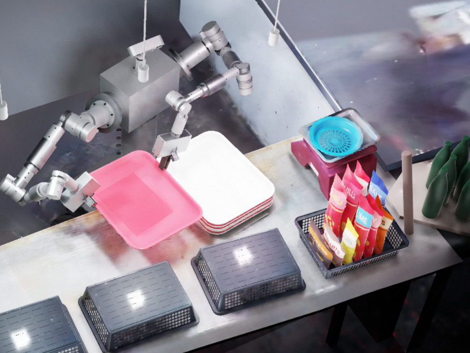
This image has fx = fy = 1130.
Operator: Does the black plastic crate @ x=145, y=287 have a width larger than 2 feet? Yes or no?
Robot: No.
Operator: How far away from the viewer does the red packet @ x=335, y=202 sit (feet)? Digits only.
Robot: 14.6
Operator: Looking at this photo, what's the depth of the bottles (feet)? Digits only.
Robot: 15.0
